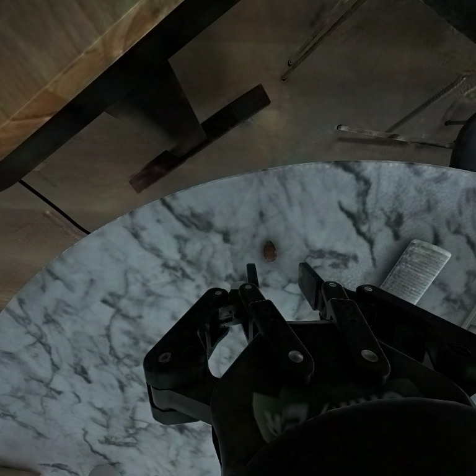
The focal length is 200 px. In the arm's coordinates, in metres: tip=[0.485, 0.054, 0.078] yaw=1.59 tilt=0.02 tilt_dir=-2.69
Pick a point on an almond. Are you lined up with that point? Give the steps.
Almond: at (268, 247)
Where the gripper would land: (271, 262)
Offset right in the picture ≈ -0.004 m
Offset up in the picture ≈ 0.015 m
Picture right, in the arm's axes = (cos(yaw), sin(yaw)) = (cos(1.59), sin(1.59)) = (-0.019, 1.000)
Picture up, in the arm's axes = (-sin(yaw), cos(yaw)) = (-1.000, -0.019)
Move = offset right · picture right + offset up · picture up = -0.004 · (-0.019, 1.000) + 0.015 · (-1.000, -0.019) = (-0.015, -0.004) m
Goal = tip + move = (0.485, 0.054) + (-0.015, -0.004) = (0.470, 0.050) m
Length of the move = √((-0.015)² + (-0.004)²) = 0.016 m
Lined up (within 0.02 m)? 0.016 < 0.02, so yes
